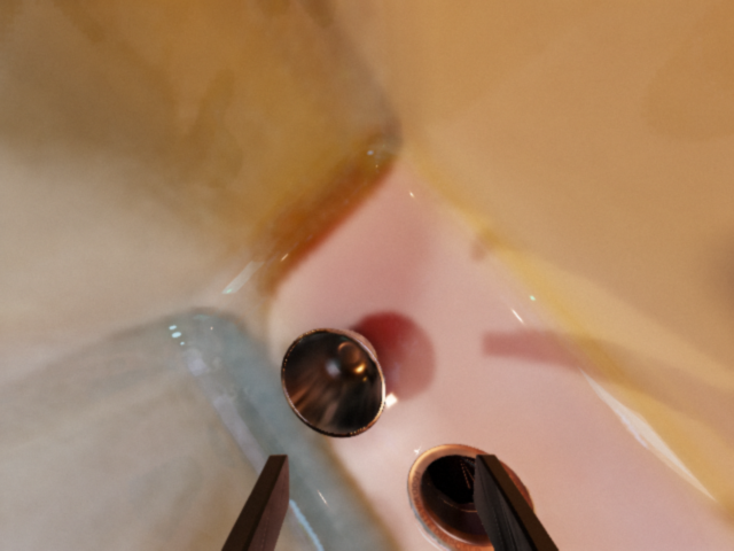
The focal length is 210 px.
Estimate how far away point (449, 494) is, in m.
0.250
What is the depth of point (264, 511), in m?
0.064
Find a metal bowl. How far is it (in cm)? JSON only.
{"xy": [348, 385], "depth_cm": 22.4}
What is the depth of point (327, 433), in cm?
18.1
